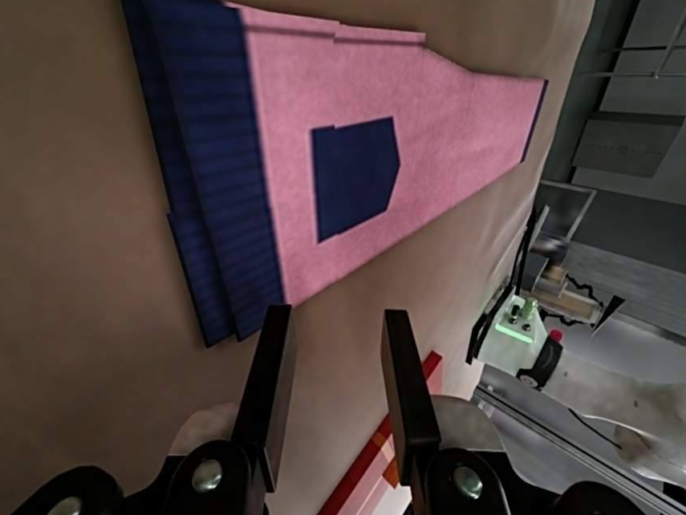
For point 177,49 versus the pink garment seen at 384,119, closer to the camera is point 177,49.
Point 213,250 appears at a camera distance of 13cm.
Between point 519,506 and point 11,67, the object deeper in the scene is point 11,67.
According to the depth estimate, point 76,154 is 9cm from the camera.
